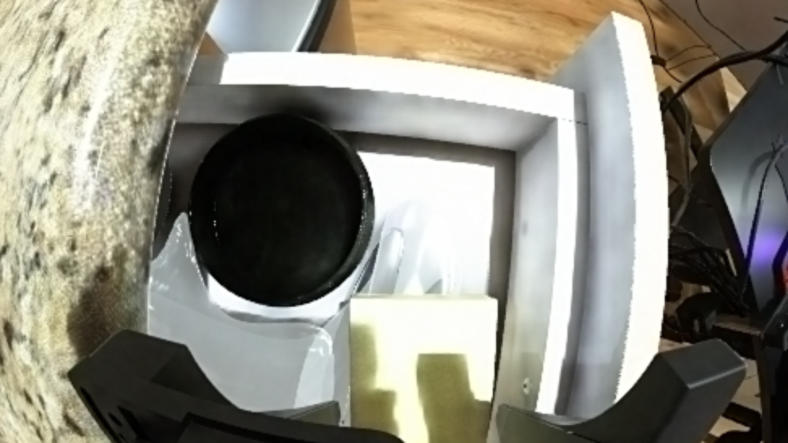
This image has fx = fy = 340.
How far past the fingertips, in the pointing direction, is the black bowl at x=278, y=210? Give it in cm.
6 cm or so.

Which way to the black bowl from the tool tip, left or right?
From what I can see, left.

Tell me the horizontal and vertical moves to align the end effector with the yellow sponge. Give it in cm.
Just 1 cm to the left and 1 cm up.

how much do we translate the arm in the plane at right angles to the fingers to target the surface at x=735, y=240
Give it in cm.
Shift 26 cm to the right and 5 cm up.

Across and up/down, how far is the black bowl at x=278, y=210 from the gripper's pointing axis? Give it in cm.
The sideways and vertical offset from the gripper's axis to the black bowl at x=278, y=210 is 7 cm to the left and 8 cm up.

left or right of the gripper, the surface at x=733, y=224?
For the surface at x=733, y=224, it's right.

